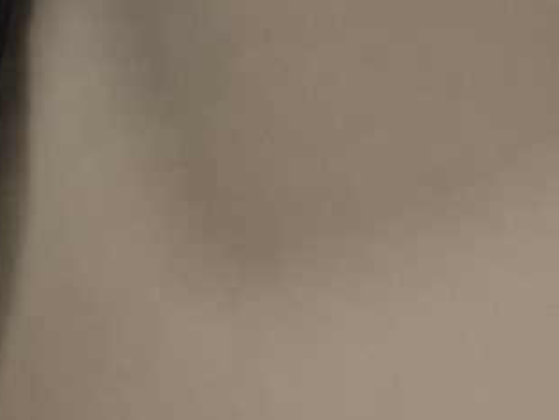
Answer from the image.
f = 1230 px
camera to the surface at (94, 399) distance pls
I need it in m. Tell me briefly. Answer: Around 0.197 m.
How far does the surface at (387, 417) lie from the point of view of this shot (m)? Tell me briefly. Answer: 0.195 m.
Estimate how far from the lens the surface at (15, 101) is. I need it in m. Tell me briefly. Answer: I'd say 0.203 m.
